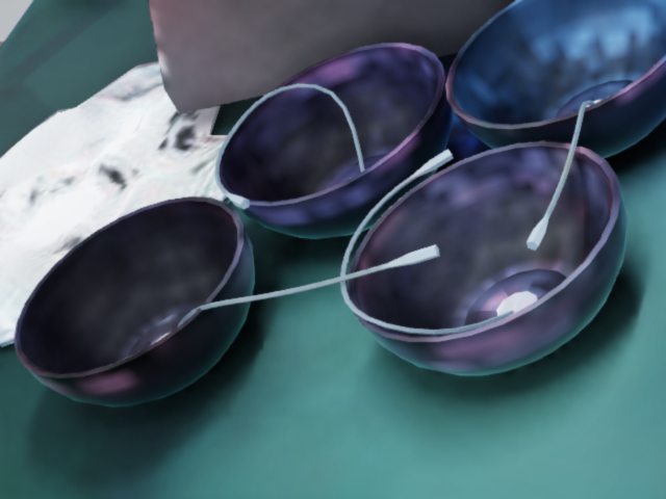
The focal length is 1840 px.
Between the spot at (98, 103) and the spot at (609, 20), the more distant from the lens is the spot at (98, 103).
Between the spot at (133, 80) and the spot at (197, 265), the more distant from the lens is the spot at (133, 80).
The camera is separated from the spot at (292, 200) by 0.541 metres.
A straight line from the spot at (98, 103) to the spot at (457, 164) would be 0.235 metres long.
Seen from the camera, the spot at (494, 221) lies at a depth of 0.520 metres.
